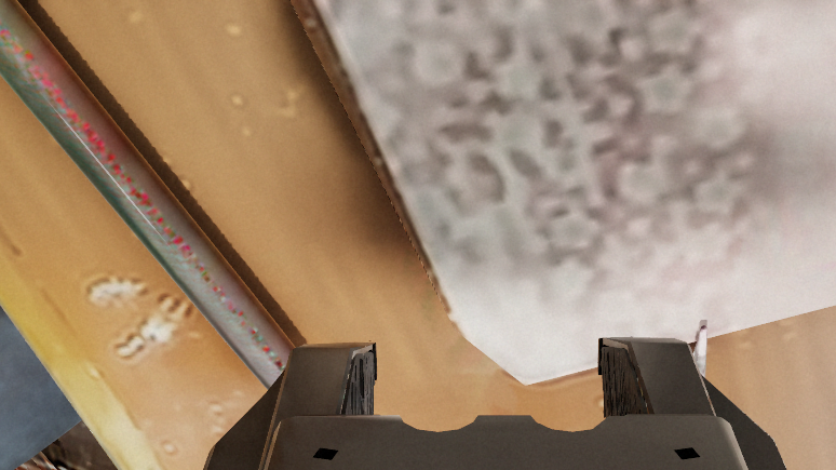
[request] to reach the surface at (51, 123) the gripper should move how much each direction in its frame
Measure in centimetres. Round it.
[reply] 6 centimeters left / 3 centimeters up / 2 centimeters forward
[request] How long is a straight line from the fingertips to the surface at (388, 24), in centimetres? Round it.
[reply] 5 centimeters
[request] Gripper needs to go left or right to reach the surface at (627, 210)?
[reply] Right
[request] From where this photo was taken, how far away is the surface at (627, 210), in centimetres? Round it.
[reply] 20 centimeters
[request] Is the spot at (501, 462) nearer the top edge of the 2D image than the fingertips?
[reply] No
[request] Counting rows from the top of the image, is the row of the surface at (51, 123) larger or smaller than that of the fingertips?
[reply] Smaller
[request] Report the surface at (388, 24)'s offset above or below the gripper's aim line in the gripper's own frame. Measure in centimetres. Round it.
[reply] 5 centimeters up
